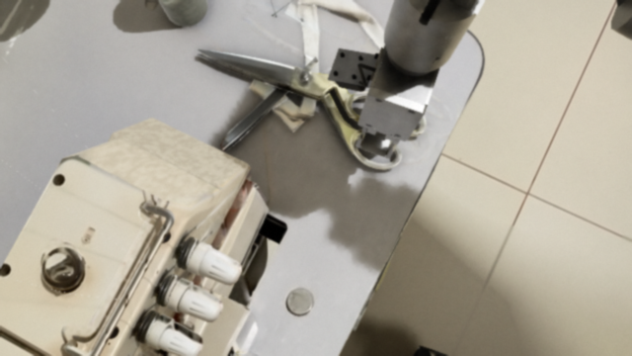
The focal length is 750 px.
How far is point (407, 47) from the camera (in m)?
0.445
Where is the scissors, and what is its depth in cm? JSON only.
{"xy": [255, 67], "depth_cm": 74.0}
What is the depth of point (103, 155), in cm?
54.5
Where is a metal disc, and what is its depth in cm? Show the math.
Position in the image: (301, 303)
Edges: (289, 291), (309, 311)
Apparent span = sqrt((309 - 289)^2 + (311 - 291)^2) = 28 px
Actual span: about 2.6 cm
Distance from the camera = focal length * actual span / apparent span = 750 * 2.6 / 28 = 69.6 cm
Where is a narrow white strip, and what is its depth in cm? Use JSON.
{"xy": [304, 13], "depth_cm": 76.7}
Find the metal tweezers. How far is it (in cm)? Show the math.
Position in the image: (265, 105)
Edges: (222, 148), (281, 89)
Apparent span = sqrt((281 - 222)^2 + (148 - 89)^2) = 83 px
Actual span: about 8.4 cm
Distance from the camera = focal length * actual span / apparent span = 750 * 8.4 / 83 = 75.9 cm
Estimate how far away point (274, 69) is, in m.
0.739
